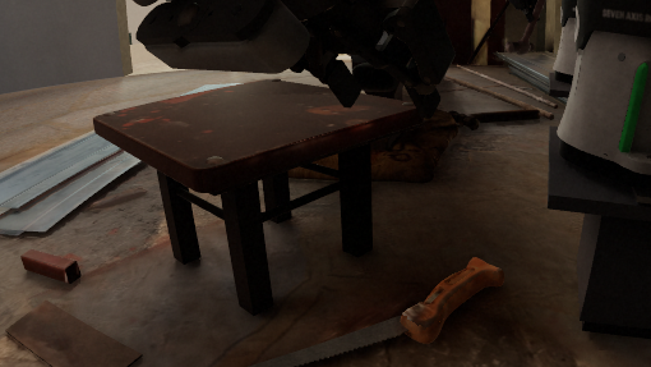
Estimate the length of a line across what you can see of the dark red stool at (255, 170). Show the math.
Physical size ≈ 31.2 cm
Endpoints: (165, 221), (386, 97)
Size in pixels = √((386 - 165)² + (221 - 97)²) = 253 px
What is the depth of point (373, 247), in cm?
64.5
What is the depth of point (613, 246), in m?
0.415
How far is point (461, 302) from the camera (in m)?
0.516
